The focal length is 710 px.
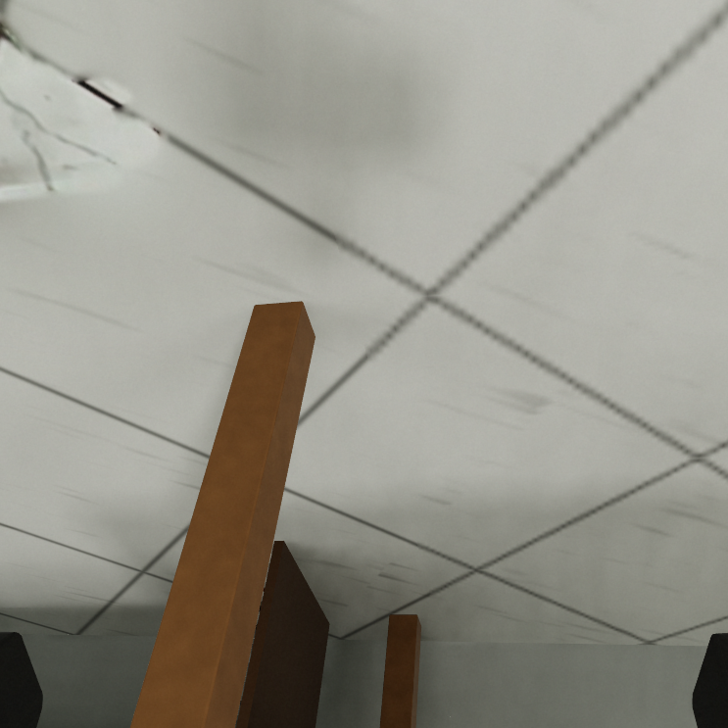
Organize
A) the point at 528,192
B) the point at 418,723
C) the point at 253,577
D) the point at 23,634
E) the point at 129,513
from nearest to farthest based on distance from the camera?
the point at 253,577 → the point at 528,192 → the point at 129,513 → the point at 418,723 → the point at 23,634

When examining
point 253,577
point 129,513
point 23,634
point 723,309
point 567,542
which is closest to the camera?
point 253,577

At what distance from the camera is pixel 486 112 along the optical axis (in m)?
0.536

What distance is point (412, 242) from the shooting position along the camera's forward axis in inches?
24.76

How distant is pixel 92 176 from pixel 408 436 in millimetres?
428

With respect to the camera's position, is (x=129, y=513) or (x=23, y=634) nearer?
(x=129, y=513)

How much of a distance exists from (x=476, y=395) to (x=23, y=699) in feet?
2.284

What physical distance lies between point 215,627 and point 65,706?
1.086m

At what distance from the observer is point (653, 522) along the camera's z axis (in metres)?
0.917

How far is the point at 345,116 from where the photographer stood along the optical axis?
1.807 feet

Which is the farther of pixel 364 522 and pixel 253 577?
pixel 364 522

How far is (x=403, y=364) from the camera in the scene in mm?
745

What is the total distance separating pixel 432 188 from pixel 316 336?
20.8 centimetres

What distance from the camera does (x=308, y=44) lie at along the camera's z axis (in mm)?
515

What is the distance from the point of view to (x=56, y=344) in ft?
2.557

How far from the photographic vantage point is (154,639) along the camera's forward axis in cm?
139.6

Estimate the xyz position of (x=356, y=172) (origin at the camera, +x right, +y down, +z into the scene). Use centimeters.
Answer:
(-0.6, -15.3, 58.5)

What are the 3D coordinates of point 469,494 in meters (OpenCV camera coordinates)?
(0.137, 0.169, 0.911)

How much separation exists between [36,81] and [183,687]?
45.1 cm

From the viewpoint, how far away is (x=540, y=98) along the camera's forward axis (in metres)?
0.523

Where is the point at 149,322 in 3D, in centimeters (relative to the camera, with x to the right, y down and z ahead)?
(-21.8, -4.1, 73.9)

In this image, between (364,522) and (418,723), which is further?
(418,723)

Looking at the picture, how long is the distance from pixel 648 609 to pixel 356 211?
0.855 m
